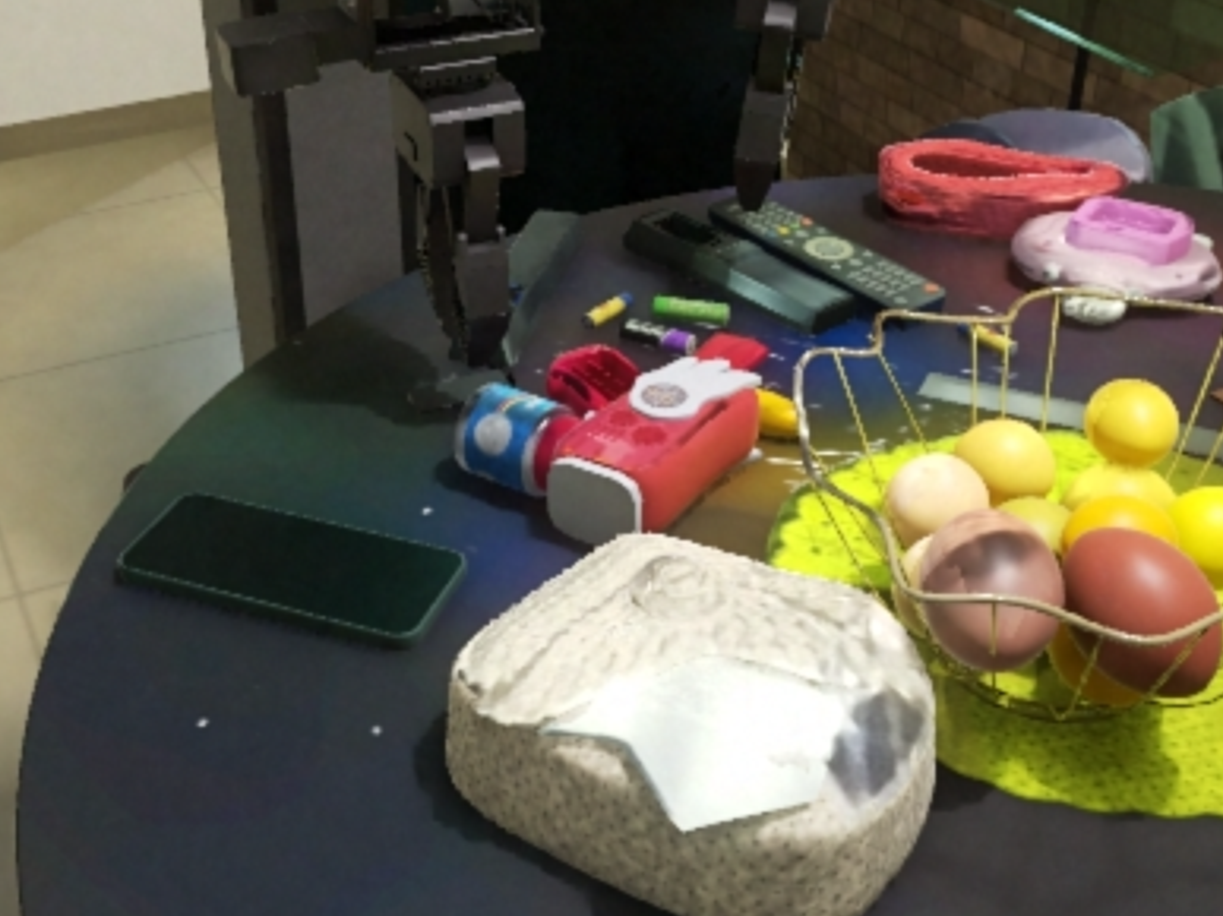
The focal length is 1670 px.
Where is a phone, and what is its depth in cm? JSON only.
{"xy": [295, 551], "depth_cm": 89.1}
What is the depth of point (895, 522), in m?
0.81
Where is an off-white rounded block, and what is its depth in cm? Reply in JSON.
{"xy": [731, 718], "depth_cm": 68.8}
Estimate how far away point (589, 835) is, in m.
0.69
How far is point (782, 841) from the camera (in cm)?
64.5
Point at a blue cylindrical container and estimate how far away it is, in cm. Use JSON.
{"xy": [507, 440], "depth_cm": 91.9}
